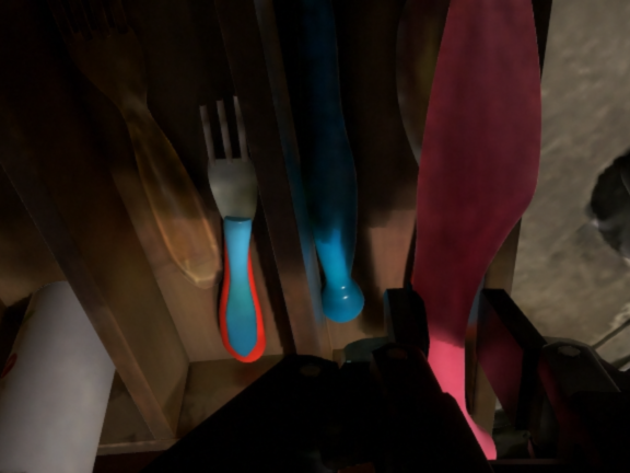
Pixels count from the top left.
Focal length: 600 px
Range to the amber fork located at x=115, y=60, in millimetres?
190 mm
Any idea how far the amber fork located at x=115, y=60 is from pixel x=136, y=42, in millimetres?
10 mm
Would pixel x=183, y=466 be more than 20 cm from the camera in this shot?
No
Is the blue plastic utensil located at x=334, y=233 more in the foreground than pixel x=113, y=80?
No
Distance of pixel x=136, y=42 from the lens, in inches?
7.3 in
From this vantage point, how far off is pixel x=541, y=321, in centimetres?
128.4 cm
